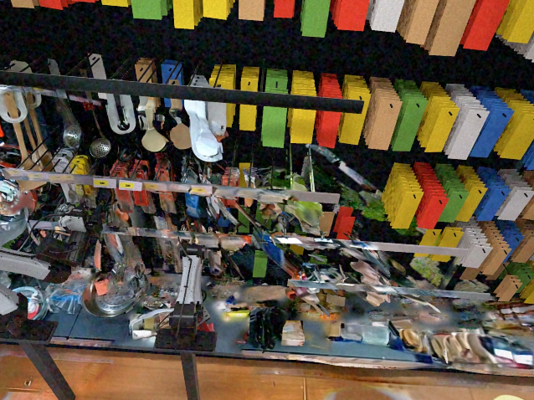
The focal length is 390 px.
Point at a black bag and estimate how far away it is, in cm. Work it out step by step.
Position in the image: (261, 322)
Edge pixels: (269, 344), (270, 308)
Apparent size = sqrt((270 - 269)^2 + (344 - 308)^2) = 36 px
True size ≈ 16.4 cm
Depth = focal length * true size / apparent size = 390 * 16.4 / 36 = 177.7 cm
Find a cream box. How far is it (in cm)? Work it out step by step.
Position in the image: (296, 330)
Edge pixels: (292, 320), (292, 345)
Apparent size = 345 - 320 = 25 px
True size ≈ 11.1 cm
Depth = focal length * true size / apparent size = 390 * 11.1 / 25 = 173.2 cm
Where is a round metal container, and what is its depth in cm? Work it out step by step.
Position in the image: (127, 289)
Edge pixels: (82, 297), (141, 294)
Apparent size = sqrt((141 - 82)^2 + (297 - 294)^2) = 59 px
True size ≈ 27.2 cm
Depth = focal length * true size / apparent size = 390 * 27.2 / 59 = 179.8 cm
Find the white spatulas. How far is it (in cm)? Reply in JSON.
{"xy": [194, 108], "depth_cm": 119.6}
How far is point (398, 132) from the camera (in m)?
1.251
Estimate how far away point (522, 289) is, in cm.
188.7
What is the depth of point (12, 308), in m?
1.231
